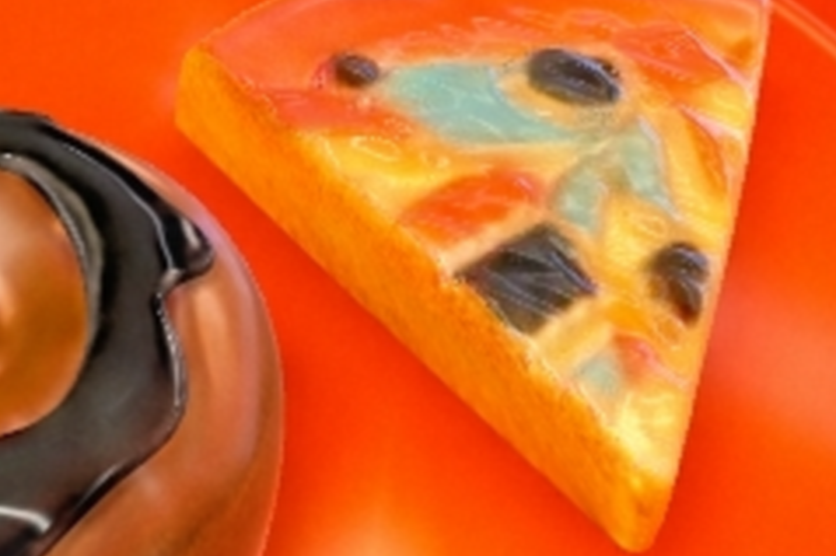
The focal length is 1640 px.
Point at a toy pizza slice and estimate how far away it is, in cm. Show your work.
Position in the image: (407, 131)
Endpoints: (199, 152), (723, 274)
Size in the image = √((723 - 199)² + (274 - 152)²) = 538 px
True size ≈ 5.6 cm
Depth = focal length · true size / size in the image = 1640 · 5.6 / 538 = 17.1 cm
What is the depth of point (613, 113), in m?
0.161
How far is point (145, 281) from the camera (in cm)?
13.0
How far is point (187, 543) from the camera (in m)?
0.123
